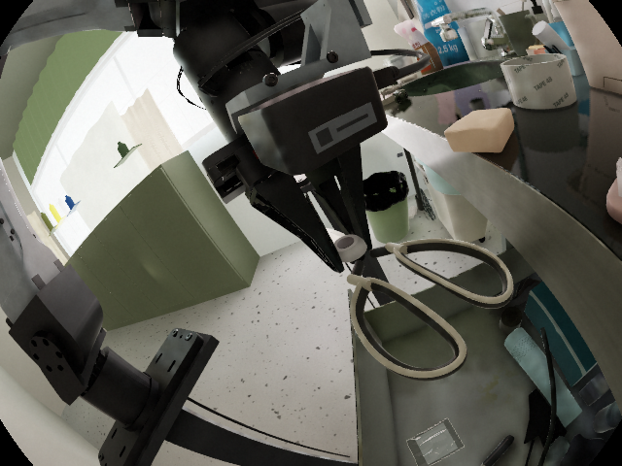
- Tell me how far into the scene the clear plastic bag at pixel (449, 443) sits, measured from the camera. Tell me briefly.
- Estimated at 0.204 m.
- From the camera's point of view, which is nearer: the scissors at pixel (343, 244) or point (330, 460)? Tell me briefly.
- The scissors at pixel (343, 244), by the look of it.
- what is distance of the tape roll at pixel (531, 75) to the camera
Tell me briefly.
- Looks like 0.128 m.
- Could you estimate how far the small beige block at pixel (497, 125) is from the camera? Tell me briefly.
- About 0.126 m from the camera.
